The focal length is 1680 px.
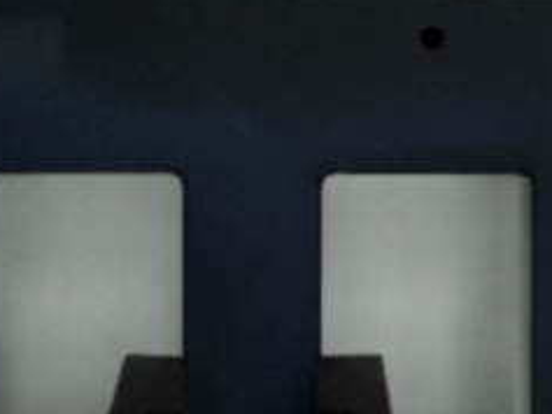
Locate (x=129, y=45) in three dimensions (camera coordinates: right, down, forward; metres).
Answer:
(-0.017, -0.019, 0.195)

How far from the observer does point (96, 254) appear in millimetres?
252

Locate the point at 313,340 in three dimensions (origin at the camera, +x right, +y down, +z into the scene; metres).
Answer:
(0.004, 0.016, 0.196)

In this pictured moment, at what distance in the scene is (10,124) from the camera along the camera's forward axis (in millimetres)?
195

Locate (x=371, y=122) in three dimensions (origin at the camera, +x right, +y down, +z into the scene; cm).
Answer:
(1.1, -1.0, 19.5)

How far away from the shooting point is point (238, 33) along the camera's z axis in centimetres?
19.5

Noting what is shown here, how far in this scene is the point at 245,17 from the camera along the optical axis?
195 millimetres

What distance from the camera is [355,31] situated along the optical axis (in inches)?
7.66

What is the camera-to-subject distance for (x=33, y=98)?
0.195 meters

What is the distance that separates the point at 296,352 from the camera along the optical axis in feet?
0.643

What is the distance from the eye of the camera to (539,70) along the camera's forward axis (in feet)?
0.638

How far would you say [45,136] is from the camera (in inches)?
7.70
